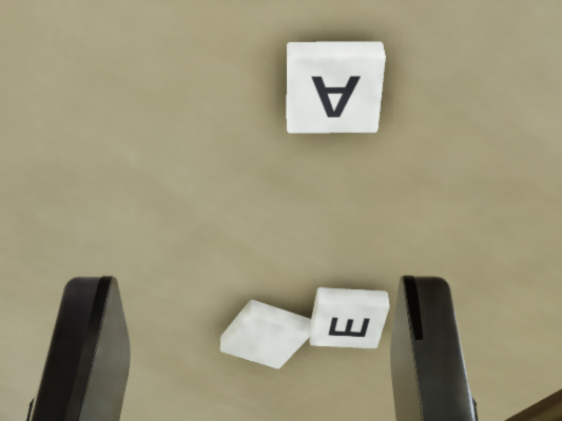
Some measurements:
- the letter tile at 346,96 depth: 15.2 cm
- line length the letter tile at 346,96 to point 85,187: 6.5 cm
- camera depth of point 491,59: 15.4 cm
